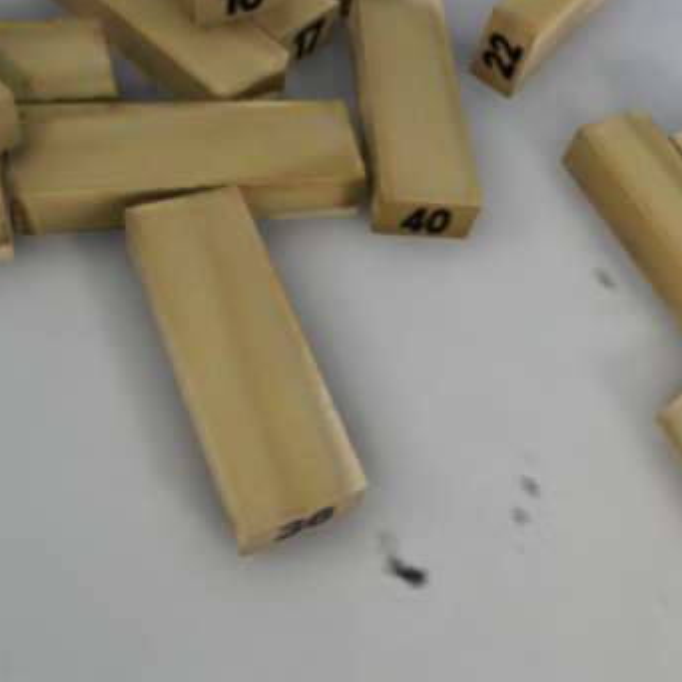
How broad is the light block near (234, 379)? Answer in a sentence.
A gripper closing on the light block near (234, 379) needs an opening of about 0.018 m.
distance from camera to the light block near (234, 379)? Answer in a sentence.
The camera is separated from the light block near (234, 379) by 0.107 m.
